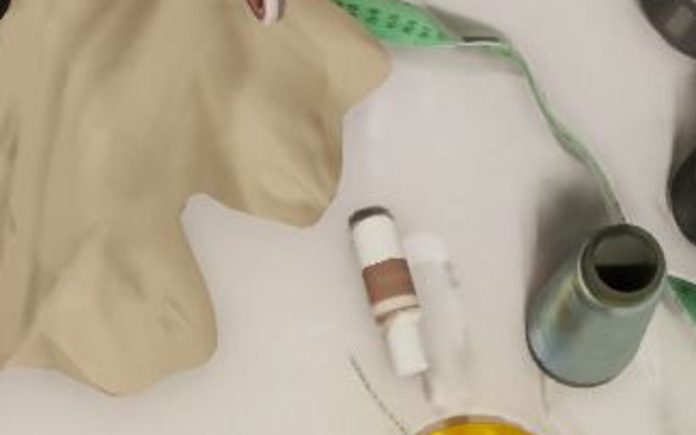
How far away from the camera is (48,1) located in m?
1.001

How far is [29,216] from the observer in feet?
3.281

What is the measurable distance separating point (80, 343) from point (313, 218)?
0.367ft

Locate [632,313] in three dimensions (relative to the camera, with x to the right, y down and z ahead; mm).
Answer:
(110, 37, 941)

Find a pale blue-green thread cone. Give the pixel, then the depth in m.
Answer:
(595, 283), 0.931 m

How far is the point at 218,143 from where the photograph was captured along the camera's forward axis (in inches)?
39.67

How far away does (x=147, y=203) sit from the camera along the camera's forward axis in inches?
39.50

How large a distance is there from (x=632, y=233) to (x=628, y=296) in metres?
0.026

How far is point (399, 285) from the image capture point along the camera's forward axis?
1.031 m

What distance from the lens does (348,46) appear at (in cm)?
103.7

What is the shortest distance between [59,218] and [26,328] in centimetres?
4.7

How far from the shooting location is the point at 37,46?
1001 mm

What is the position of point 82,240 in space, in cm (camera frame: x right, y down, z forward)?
(-10.8, 0.9, 98.5)

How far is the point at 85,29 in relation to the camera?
3.286 ft
